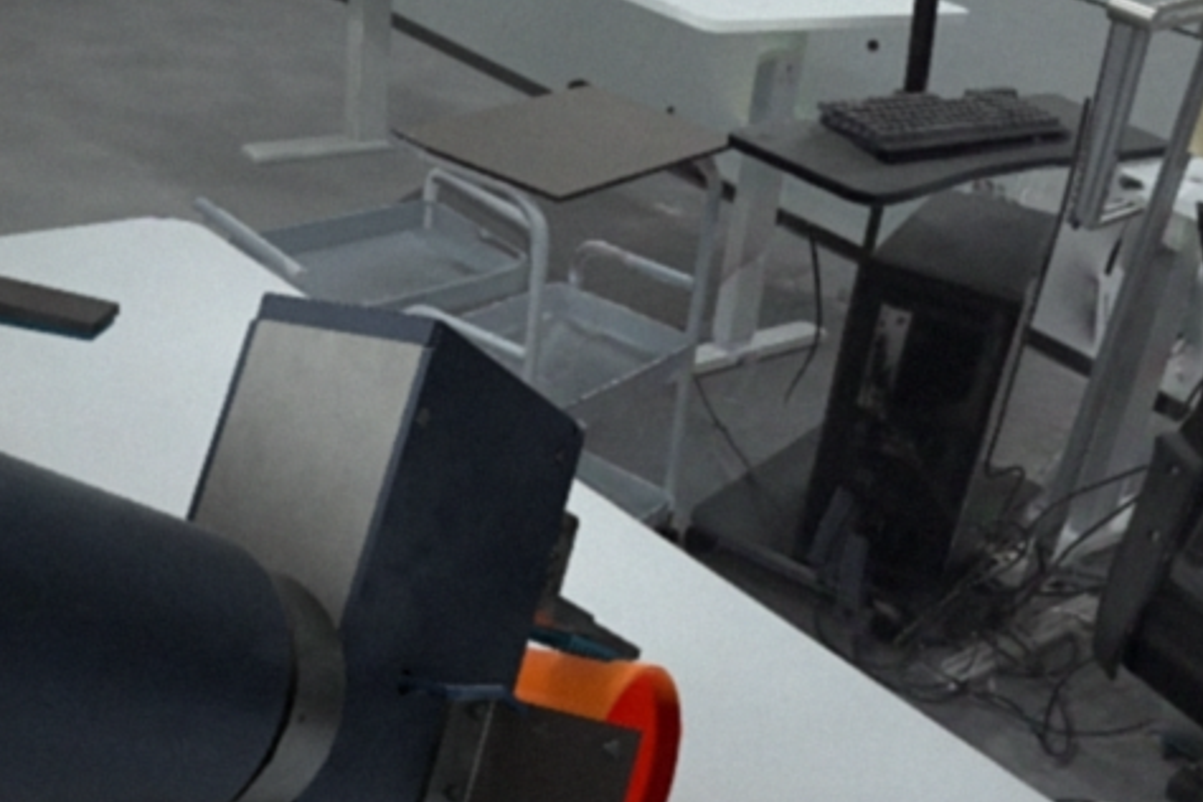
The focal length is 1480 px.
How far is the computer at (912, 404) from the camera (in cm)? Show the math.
True size ≈ 22.3 cm
Edges: (835, 382), (991, 428)
Apparent size = √((991 - 835)² + (428 - 382)²) = 163 px
Depth = focal length · true size / apparent size = 1480 · 22.3 / 163 = 202.5 cm
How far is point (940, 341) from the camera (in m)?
1.98
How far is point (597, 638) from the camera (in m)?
0.41
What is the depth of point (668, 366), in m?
2.02
